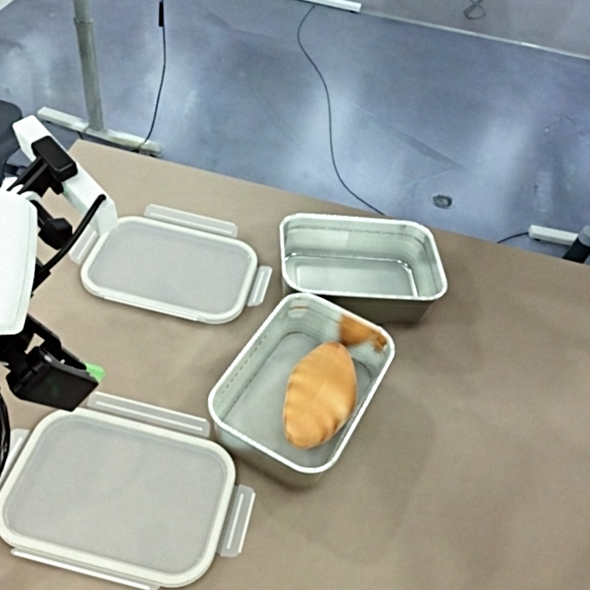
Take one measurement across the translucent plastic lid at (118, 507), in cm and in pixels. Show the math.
True size ≈ 15.8 cm
Edge pixels: (101, 577), (146, 403)
Size in pixels = √((146 - 101)² + (577 - 403)²) = 180 px
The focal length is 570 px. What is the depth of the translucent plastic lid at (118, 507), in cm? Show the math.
Depth = focal length · true size / size in pixels = 570 · 15.8 / 180 = 50.0 cm
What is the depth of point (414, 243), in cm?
71.7
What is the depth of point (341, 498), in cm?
53.6
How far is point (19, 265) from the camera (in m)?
0.258
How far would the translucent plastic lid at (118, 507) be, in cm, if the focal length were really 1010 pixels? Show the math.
Depth = focal length · true size / size in pixels = 1010 · 15.8 / 180 = 88.7 cm
